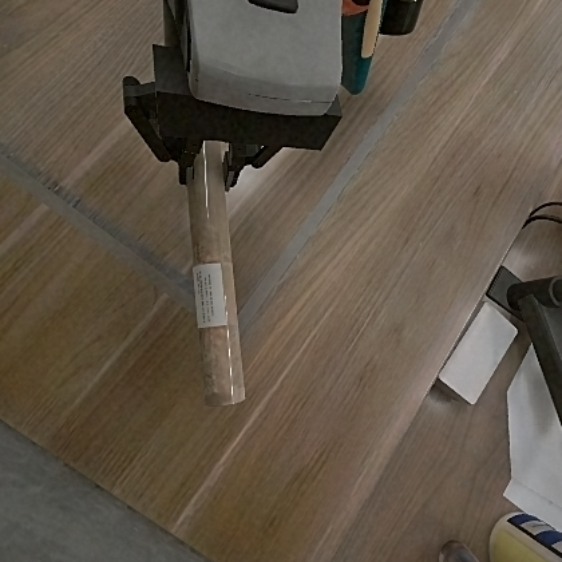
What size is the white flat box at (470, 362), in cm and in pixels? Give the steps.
Actual span ≈ 13.8 cm
Opposite edges: (450, 397), (500, 314)
Span in pixels = √((500 - 450)² + (397 - 314)²) = 97 px
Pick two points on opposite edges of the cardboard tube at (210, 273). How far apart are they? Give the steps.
Actual span ≈ 3.6 cm
Opposite edges: (194, 275), (232, 271)
Span in pixels = √((232 - 194)² + (275 - 271)²) = 38 px
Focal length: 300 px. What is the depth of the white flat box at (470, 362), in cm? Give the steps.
Depth = focal length · actual span / span in pixels = 300 · 13.8 / 97 = 42.7 cm
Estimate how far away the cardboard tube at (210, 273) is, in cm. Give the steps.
Depth = focal length · actual span / span in pixels = 300 · 3.6 / 38 = 28.4 cm
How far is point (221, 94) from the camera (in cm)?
12.3
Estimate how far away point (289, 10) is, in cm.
11.9
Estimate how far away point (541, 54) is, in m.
0.501
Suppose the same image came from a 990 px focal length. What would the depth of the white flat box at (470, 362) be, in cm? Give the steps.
Depth = focal length · actual span / span in pixels = 990 · 13.8 / 97 = 140.8 cm
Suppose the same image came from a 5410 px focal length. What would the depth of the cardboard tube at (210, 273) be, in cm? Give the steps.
Depth = focal length · actual span / span in pixels = 5410 · 3.6 / 38 = 512.5 cm
